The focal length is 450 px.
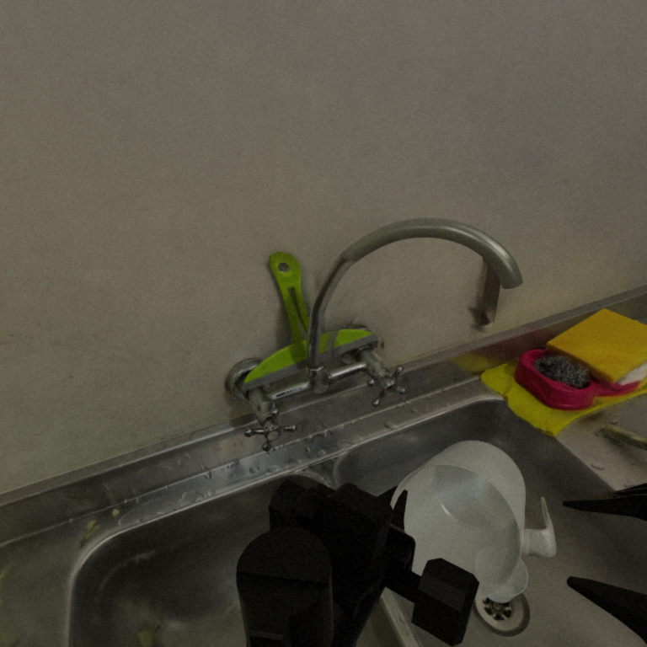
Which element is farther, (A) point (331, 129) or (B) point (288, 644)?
(A) point (331, 129)

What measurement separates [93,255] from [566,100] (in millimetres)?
603

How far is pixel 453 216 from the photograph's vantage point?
1.994 feet

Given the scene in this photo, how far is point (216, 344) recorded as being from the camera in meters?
0.568

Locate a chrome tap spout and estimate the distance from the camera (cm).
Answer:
(462, 237), 36.0 cm

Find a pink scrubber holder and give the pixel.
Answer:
(548, 394)

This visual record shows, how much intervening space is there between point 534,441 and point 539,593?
0.675ft

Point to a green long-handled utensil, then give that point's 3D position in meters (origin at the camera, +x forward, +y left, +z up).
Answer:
[281, 363], at (0.586, 0.054, -0.052)

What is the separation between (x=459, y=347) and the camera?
739mm

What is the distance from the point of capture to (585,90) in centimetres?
58.6

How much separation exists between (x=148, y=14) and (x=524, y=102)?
43.6 cm

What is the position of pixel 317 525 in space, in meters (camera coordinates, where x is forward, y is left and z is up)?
(0.345, 0.005, -0.154)

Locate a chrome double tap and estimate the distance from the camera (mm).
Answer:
(261, 393), 573 mm

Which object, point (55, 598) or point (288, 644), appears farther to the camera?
point (55, 598)

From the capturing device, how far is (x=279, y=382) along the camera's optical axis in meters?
0.637

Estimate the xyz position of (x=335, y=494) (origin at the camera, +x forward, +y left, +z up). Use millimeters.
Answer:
(342, -9, -130)

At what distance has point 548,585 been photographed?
631 mm

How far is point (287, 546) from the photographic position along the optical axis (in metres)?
0.283

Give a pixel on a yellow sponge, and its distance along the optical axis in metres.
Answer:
(621, 338), 0.725 metres

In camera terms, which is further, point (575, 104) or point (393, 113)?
point (575, 104)

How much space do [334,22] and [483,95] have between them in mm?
204

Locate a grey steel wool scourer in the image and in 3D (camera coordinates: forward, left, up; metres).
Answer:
(562, 365), at (0.703, -0.372, -0.065)

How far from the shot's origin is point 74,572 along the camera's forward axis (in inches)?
20.88
